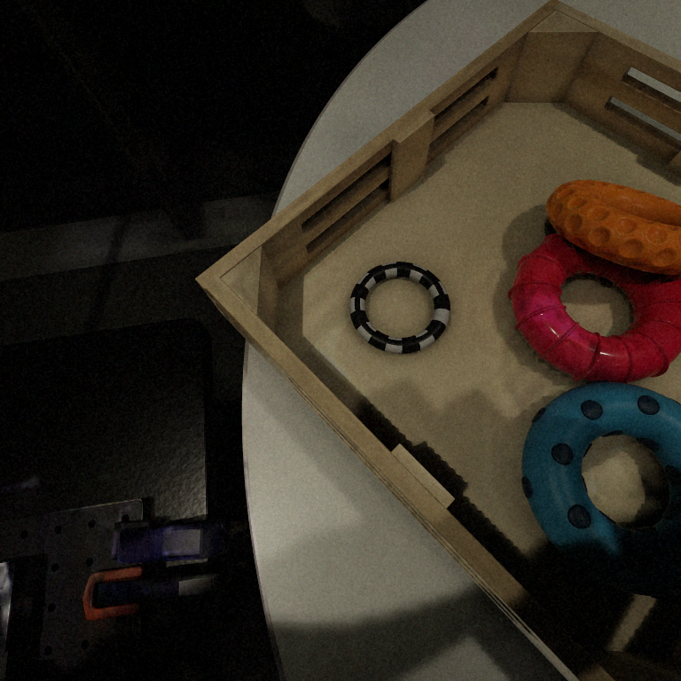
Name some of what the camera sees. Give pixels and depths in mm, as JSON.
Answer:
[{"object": "blue ring", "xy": [559, 496], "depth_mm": 188}, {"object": "orange ring", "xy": [635, 242], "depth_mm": 200}]

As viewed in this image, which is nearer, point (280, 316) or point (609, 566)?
point (609, 566)

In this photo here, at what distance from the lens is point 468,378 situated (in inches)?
9.29

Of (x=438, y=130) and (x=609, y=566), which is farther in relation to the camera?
(x=438, y=130)

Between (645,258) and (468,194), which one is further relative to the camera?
(468,194)

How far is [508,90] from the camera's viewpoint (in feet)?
0.993

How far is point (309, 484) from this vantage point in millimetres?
222

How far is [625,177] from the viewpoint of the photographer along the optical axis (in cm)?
28.1

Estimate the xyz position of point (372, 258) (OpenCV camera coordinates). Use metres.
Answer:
(0.021, -0.054, 0.268)

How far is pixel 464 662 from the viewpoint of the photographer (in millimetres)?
190

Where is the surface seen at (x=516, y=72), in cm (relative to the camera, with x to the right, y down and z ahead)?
(12.4, -19.0, 28.9)

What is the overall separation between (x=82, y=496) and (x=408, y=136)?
0.355 m

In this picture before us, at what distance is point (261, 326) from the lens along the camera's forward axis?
19.7cm

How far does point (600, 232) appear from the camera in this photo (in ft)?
0.679

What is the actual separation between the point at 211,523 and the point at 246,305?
15.5 cm

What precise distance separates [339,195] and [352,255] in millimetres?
40

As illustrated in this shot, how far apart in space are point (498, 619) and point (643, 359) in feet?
0.481

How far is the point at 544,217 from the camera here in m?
0.273
